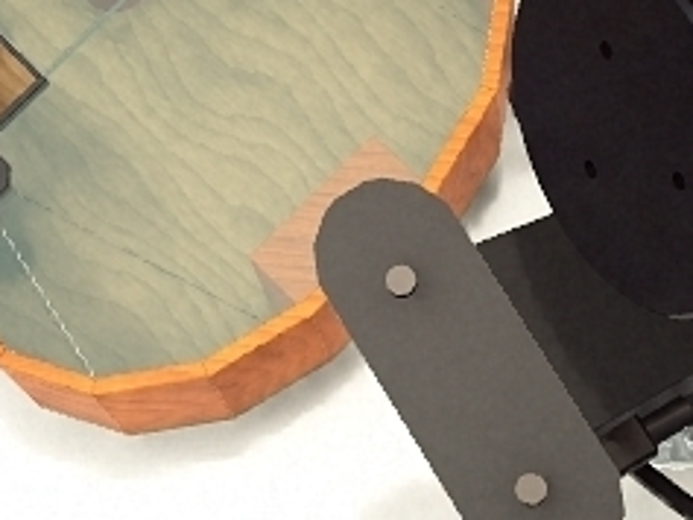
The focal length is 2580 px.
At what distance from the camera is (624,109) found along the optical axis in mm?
402

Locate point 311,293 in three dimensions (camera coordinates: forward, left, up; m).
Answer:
(0.602, 0.008, -0.008)

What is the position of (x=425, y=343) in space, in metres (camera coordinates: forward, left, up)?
(0.474, -0.014, -0.015)

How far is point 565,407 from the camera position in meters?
0.469

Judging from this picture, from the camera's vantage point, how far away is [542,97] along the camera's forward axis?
42.1cm

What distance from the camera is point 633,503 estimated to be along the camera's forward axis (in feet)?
2.124

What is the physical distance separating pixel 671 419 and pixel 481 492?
0.132 ft

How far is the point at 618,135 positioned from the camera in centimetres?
40.6

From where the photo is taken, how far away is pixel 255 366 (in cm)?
61.6

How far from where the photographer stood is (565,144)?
1.377ft

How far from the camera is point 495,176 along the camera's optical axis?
2.194 ft

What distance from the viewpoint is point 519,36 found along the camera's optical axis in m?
0.421

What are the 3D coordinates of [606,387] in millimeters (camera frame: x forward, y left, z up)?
(473, -48, -23)
